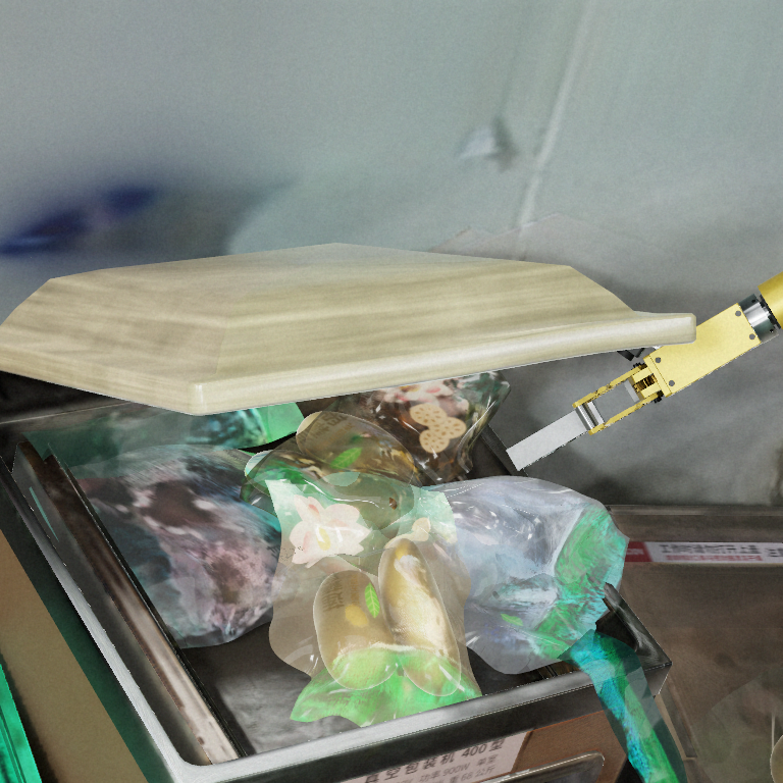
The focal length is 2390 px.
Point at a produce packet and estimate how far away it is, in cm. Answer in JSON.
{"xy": [397, 599], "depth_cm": 204.6}
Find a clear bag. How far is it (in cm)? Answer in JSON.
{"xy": [529, 541], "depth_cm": 216.7}
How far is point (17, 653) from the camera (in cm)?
211.3
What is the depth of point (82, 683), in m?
1.992
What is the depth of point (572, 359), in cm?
253.9
